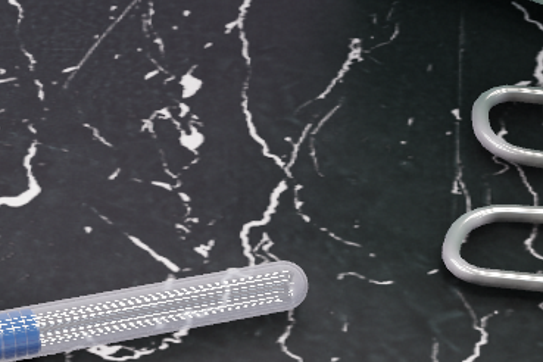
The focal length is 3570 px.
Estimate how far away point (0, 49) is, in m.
0.94
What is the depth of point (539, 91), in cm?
91.7
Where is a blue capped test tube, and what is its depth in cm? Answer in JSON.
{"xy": [124, 318], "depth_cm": 84.3}
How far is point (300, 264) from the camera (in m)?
0.87
